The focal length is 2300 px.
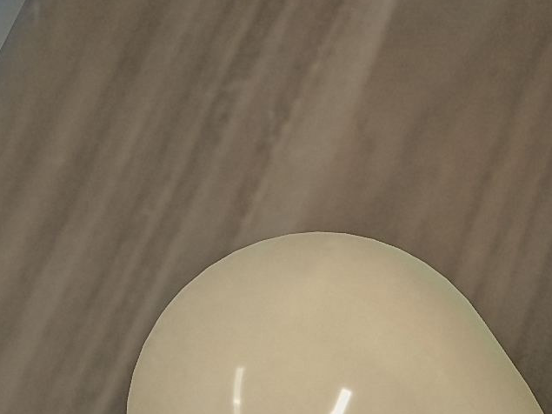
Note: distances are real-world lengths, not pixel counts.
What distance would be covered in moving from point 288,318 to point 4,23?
0.15m

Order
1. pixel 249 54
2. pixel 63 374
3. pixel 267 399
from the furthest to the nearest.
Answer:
pixel 249 54 > pixel 63 374 > pixel 267 399

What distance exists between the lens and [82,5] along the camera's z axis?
51.5 centimetres

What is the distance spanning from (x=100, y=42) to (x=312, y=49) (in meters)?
0.05

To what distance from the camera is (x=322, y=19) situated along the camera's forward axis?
0.51 metres

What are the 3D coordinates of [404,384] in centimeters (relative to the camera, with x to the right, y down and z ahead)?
(2.1, 3.0, 38.4)

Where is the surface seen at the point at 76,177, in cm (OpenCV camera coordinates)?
(-4.2, -0.6, 48.9)

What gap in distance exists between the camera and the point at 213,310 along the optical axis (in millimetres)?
395

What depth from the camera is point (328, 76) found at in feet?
1.65

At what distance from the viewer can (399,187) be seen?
1.595ft

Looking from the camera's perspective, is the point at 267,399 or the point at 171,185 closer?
the point at 267,399

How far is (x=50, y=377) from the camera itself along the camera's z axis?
0.46 meters

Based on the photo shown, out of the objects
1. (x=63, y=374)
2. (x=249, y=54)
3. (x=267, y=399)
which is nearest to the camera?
(x=267, y=399)

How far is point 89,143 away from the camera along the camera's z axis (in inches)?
19.45

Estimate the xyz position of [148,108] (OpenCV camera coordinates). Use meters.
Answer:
(-0.028, -0.021, 0.499)

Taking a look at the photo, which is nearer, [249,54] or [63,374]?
[63,374]

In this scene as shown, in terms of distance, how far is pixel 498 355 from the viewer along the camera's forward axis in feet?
1.32

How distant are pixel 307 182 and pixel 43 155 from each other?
0.06 metres

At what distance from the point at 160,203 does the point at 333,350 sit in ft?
0.36

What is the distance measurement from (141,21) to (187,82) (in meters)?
0.02

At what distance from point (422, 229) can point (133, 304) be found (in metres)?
0.06

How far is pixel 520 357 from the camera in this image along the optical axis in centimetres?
46.3
